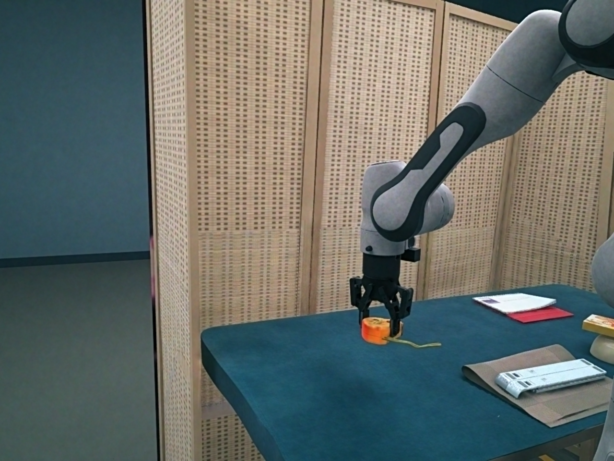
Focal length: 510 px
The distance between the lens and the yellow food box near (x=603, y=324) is 1.26 m.
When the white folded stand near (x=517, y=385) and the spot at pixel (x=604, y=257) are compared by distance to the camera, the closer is the spot at pixel (x=604, y=257).
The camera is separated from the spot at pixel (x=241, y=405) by 1.01 m.
